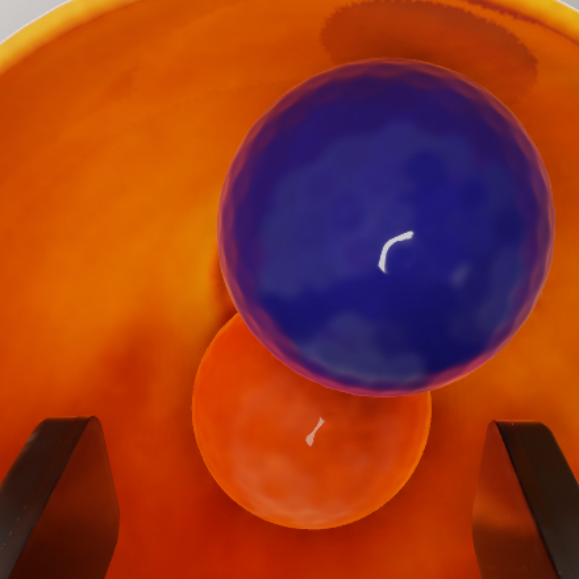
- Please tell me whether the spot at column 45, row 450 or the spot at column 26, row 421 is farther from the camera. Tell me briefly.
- The spot at column 26, row 421 is further.
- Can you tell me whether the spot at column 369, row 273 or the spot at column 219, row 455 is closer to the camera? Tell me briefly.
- The spot at column 369, row 273 is closest.
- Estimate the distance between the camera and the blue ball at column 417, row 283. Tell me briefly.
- That's 58 mm.
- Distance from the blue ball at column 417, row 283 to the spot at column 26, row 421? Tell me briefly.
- 76 mm
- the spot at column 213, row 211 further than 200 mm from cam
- No.
